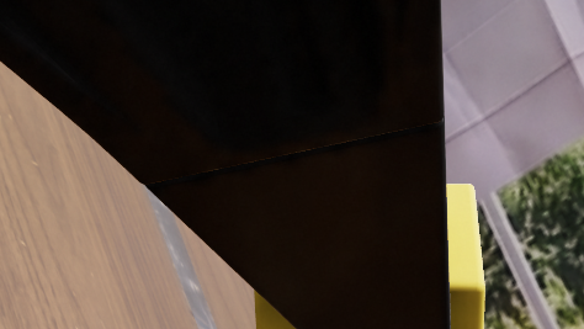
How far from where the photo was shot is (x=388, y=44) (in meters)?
0.12

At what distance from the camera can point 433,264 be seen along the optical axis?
0.456 feet

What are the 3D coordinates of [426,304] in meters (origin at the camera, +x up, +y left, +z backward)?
(-0.014, -0.014, -0.143)

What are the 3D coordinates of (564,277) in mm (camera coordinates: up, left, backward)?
(-69, -166, -859)

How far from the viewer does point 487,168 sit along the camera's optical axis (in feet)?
2.97

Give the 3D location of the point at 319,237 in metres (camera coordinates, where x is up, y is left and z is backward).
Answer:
(-0.007, -0.003, -0.136)

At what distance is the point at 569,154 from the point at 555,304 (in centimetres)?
9.4

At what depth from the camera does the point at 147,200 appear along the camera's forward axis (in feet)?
2.21

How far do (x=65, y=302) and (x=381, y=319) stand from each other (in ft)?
1.40

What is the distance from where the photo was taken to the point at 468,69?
0.93 meters

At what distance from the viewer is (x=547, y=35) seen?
2.960 ft

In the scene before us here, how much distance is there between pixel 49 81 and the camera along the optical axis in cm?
12.2

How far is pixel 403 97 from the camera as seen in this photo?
125 mm

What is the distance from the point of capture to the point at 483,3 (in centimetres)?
93.4
